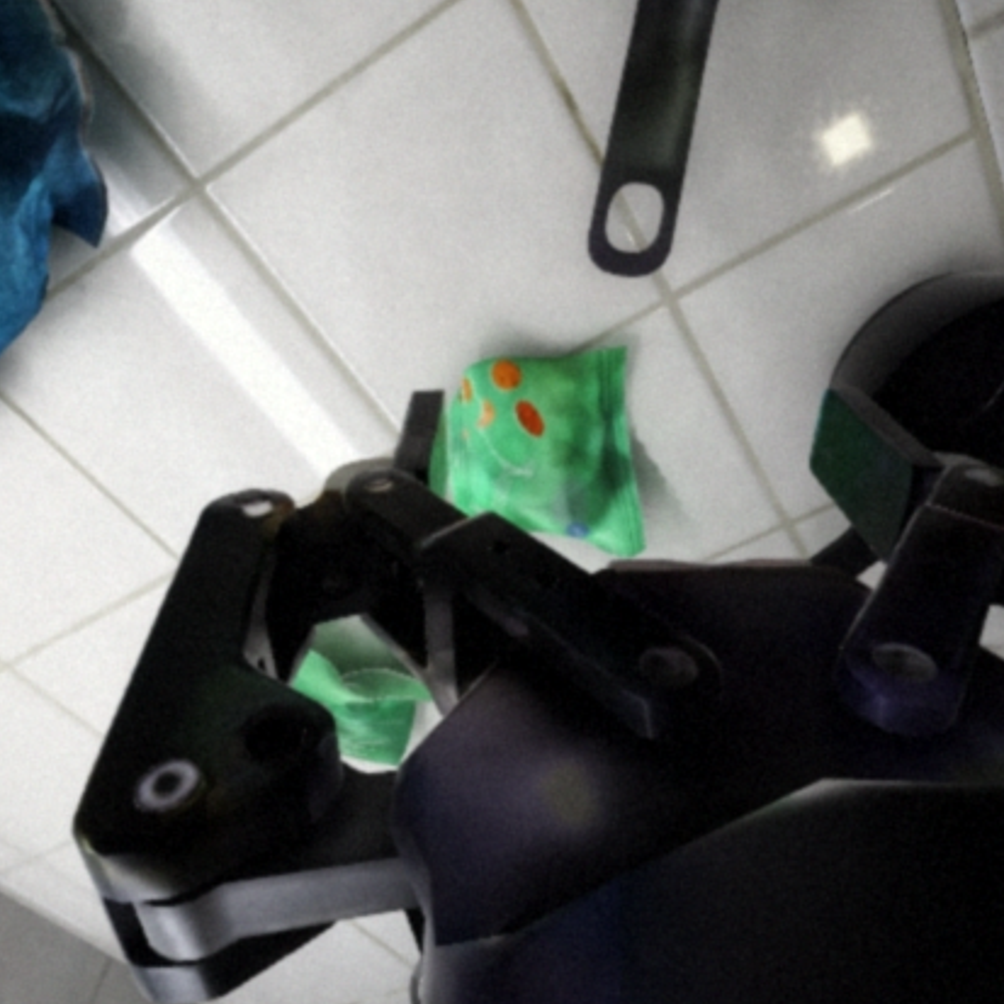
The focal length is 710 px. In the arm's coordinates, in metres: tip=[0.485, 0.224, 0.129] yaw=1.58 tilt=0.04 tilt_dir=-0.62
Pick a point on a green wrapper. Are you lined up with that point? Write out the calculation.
Green wrapper: at (506, 463)
Going straight down, the gripper lands at: (592, 301)
Offset right in the image ≈ -0.029 m
Offset up in the image ≈ -0.050 m
Image right, in the arm's axes = (cos(yaw), sin(yaw)) = (cos(1.58), sin(1.58)) = (-0.009, 1.000)
Image up, in the arm's axes = (-sin(yaw), cos(yaw)) = (-1.000, -0.009)
Move = offset right × image right + offset up × image up = -0.029 × (-0.009, 1.000) + (-0.050) × (-1.000, -0.009) = (0.050, -0.029) m
New position = tip + move = (0.485, 0.224) + (0.050, -0.029) = (0.535, 0.195) m
Distance to move = √(0.050² + (-0.029)²) = 0.058 m
Lined up (within 0.02 m)? 0.058 ≥ 0.02, so no
